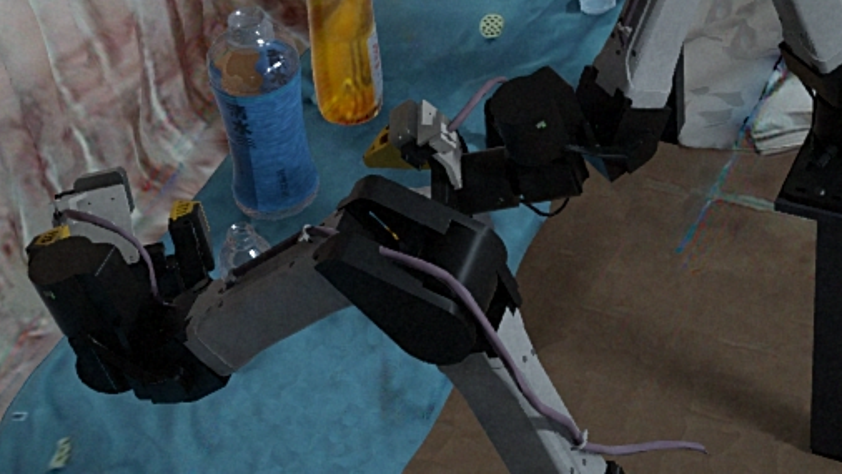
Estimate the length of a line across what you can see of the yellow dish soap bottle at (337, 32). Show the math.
Real size ≈ 6.9 cm
Endpoints: (309, 36), (375, 29)
Size in the image = sqrt((375 - 309)^2 + (36 - 29)^2) = 66 px
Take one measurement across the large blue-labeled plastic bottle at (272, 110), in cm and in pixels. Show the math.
Real size ≈ 7.9 cm
Endpoints: (223, 119), (302, 106)
Size in the image = sqrt((302 - 223)^2 + (119 - 106)^2) = 80 px
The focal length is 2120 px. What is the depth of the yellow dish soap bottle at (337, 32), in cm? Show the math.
Depth = focal length * real size / size in the image = 2120 * 6.9 / 66 = 221.6 cm
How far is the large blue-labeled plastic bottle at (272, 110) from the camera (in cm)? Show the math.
Depth = focal length * real size / size in the image = 2120 * 7.9 / 80 = 209.3 cm
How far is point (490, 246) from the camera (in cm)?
153.6
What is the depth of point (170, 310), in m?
1.681
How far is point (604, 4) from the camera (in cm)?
237.2
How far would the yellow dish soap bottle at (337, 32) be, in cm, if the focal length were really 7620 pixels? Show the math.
Depth = focal length * real size / size in the image = 7620 * 6.9 / 66 = 796.6 cm
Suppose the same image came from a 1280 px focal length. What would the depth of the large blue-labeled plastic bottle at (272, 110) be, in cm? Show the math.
Depth = focal length * real size / size in the image = 1280 * 7.9 / 80 = 126.4 cm
